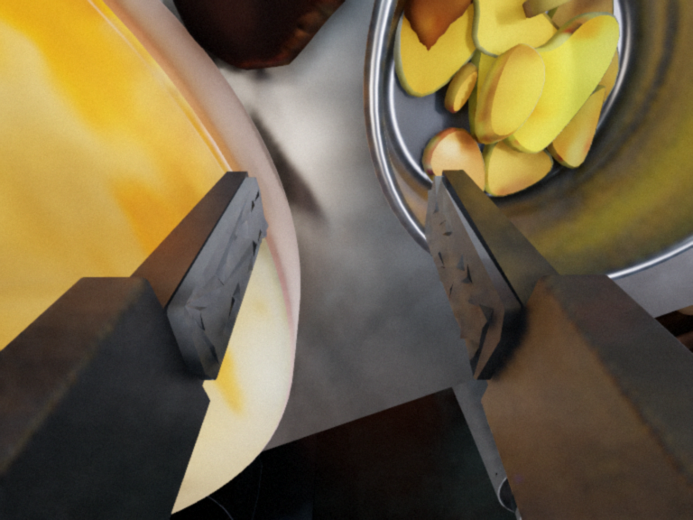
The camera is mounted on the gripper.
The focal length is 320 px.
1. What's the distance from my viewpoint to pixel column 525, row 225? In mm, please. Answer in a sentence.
Pixel column 525, row 225 lies at roughly 178 mm from the camera.
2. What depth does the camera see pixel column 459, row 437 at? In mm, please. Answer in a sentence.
Pixel column 459, row 437 appears at a camera distance of 951 mm.
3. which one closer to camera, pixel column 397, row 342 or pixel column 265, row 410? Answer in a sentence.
Of pixel column 397, row 342 and pixel column 265, row 410, the shallower in depth is pixel column 265, row 410.
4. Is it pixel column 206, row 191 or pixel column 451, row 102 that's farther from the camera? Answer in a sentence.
Between pixel column 206, row 191 and pixel column 451, row 102, the more distant from the lens is pixel column 451, row 102.
